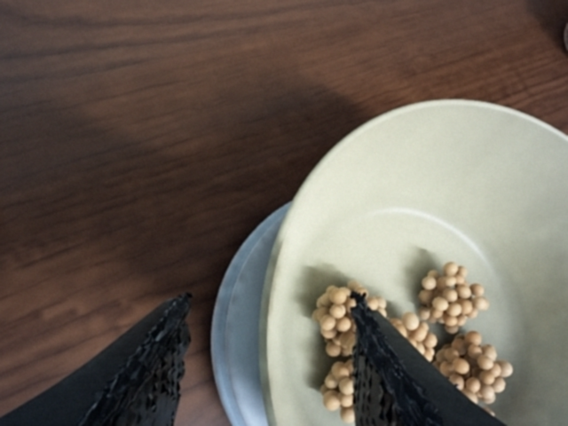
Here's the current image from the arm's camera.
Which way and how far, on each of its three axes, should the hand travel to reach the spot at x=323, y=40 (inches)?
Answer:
Looks like 1.1 inches right, 1.6 inches up and 8.7 inches forward.
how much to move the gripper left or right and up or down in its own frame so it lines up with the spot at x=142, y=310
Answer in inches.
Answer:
The in-plane displacement from the gripper axis to the spot at x=142, y=310 amounts to 2.6 inches left and 2.7 inches down.
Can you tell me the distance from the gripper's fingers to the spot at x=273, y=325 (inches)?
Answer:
Around 2.0 inches to the spot at x=273, y=325.
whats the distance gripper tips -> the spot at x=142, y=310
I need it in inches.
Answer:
I estimate 4.9 inches.
